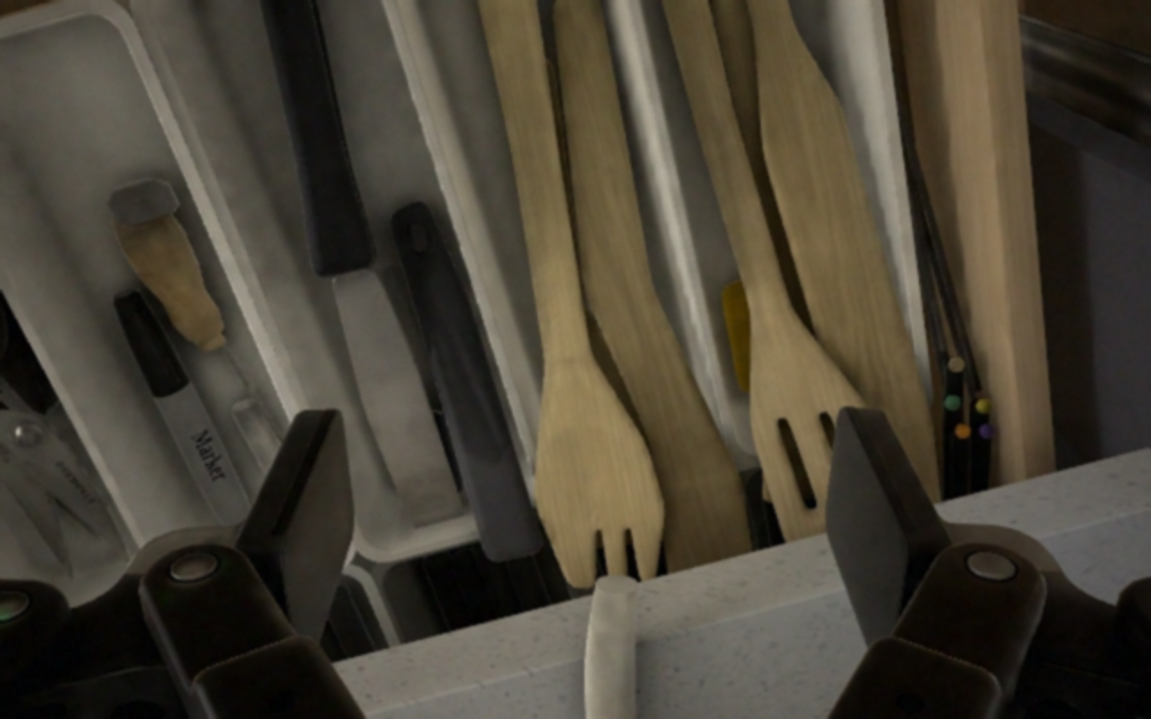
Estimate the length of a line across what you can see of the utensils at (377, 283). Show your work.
Physical size ≈ 5.5 cm
Edge pixels: (336, 299), (451, 257)
Size in the image = √((451 − 336)² + (299 − 257)²) = 122 px
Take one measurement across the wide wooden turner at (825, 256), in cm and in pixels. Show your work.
Physical size ≈ 4.1 cm
Edge pixels: (795, 265), (880, 240)
Size in the image = √((880 − 795)² + (265 − 240)²) = 89 px
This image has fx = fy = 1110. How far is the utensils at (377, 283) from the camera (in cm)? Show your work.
Depth = focal length × physical size / size in the image = 1110 × 5.5 / 122 = 50.0 cm
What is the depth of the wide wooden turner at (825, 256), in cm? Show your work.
Depth = focal length × physical size / size in the image = 1110 × 4.1 / 89 = 51.1 cm
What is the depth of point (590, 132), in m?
0.49
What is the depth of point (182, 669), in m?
0.11
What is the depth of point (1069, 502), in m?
0.44
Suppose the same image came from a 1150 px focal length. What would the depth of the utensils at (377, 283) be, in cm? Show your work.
Depth = focal length × physical size / size in the image = 1150 × 5.5 / 122 = 51.8 cm
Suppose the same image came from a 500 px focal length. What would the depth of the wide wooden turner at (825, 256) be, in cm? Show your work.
Depth = focal length × physical size / size in the image = 500 × 4.1 / 89 = 23.0 cm
